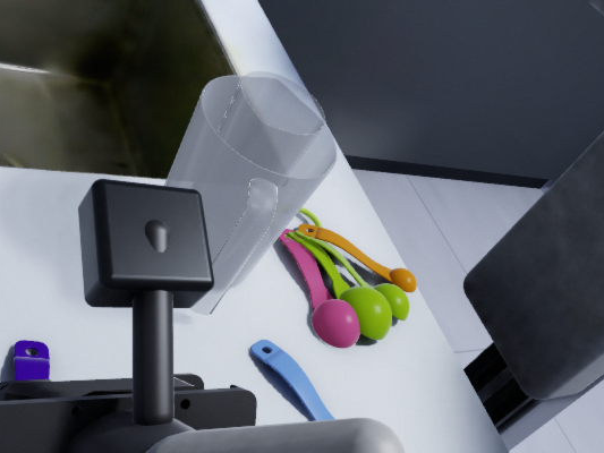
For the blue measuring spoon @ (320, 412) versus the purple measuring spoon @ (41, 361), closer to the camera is the purple measuring spoon.
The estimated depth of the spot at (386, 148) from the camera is 2078 mm.
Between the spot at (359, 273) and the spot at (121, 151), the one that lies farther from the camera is the spot at (121, 151).
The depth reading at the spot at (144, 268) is 247 mm.
